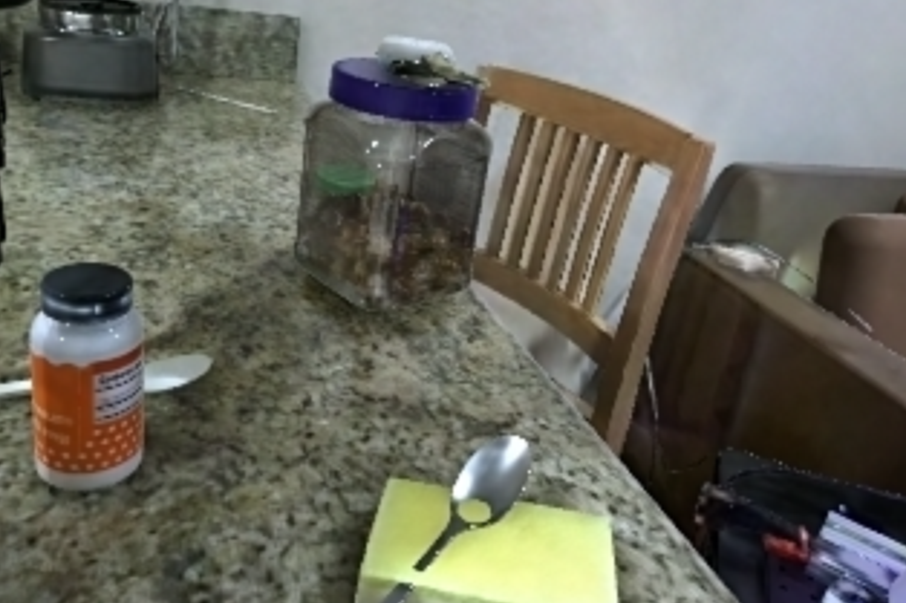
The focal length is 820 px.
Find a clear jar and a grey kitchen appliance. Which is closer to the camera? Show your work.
Clear jar: at (370, 226), depth: about 60.1 cm
Grey kitchen appliance: at (79, 41), depth: about 100.5 cm
Comparison: 60.1 < 100.5
Closer: clear jar
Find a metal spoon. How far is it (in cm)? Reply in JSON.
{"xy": [509, 460], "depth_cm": 42.3}
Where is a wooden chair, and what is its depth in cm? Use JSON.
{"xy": [685, 191], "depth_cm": 107.9}
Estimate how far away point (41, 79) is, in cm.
100.8
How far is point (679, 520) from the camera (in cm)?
170.1
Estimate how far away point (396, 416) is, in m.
0.51
